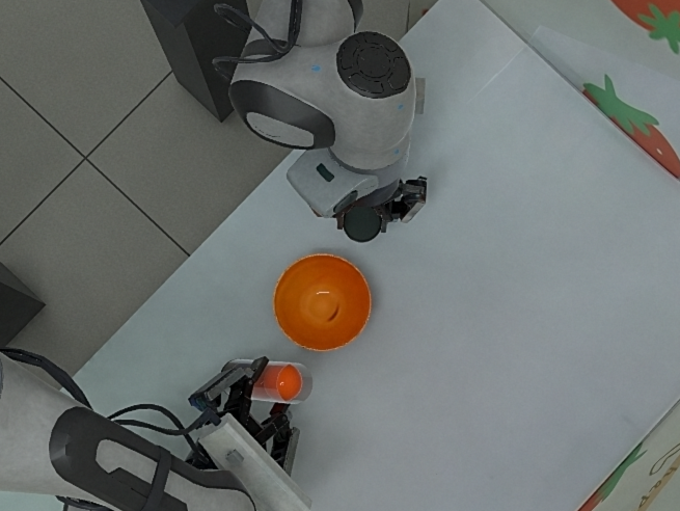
Q1. Is the camera more than 0.63m away from the point at (450,286)?
A1. Yes

Q2. Figure out whether the clear ball sleeve at (262,386) or the point at (299,95) is nearer the camera. Answer in a sentence.
A2. The point at (299,95) is closer.

Q3. How far apart, point to point, are the orange bowl at (316,300) and the point at (224,210) in m? Answer in a sentence.
A3. I get 0.79m.

Q4. Which would the camera see as farther away: the point at (96,385) or the point at (369,157)? Tell me briefly.
A4. Looks like the point at (96,385).

Q5. From where the camera stands, is the point at (508,468) or the point at (224,210) closer? Answer in a sentence.
A5. The closer one is the point at (508,468).

Q6. Distance of the orange bowl at (316,300) from the lens in m? Tell me briefly.
A6. About 1.54m.

Q7. In this picture, how far from the camera is the point at (381,232) in m? Tell me briefly.
A7. Maybe 1.50m.

